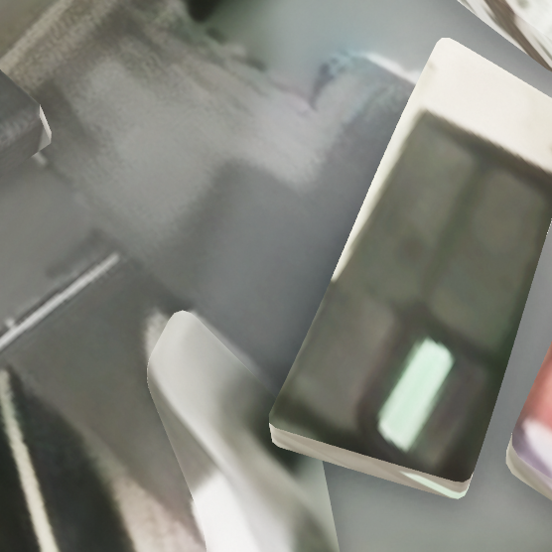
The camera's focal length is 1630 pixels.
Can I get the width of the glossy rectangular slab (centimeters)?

4.8 cm.

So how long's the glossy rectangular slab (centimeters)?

11.2 cm.

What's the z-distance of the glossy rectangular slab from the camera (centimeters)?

42.2 cm.

